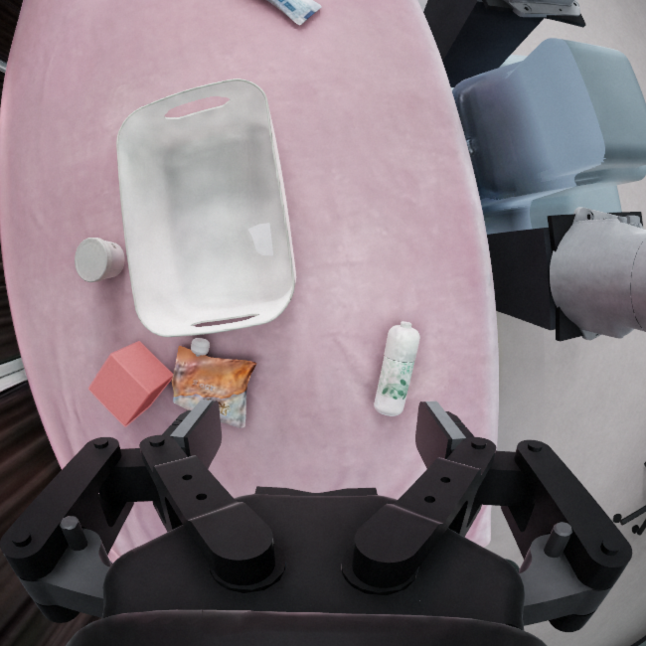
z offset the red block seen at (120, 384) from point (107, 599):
32.4 centimetres
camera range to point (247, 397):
43.8 centimetres
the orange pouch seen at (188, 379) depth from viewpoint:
40.8 centimetres
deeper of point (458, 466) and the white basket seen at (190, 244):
the white basket seen at (190, 244)
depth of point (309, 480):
46.0 centimetres
